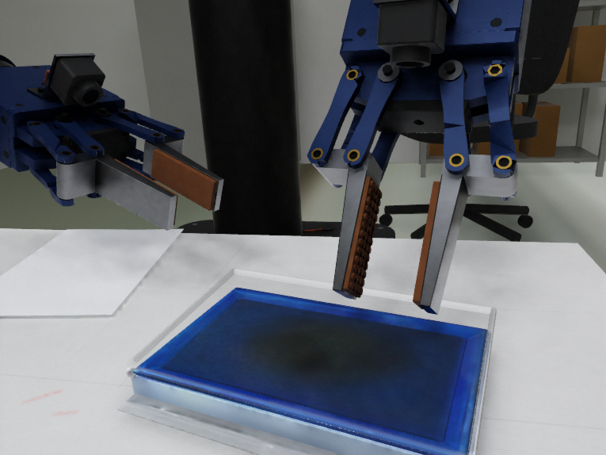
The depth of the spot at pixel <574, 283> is 0.298 m.
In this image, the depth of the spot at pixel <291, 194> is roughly 0.824 m.
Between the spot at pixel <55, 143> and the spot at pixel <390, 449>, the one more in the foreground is the spot at pixel <390, 449>.
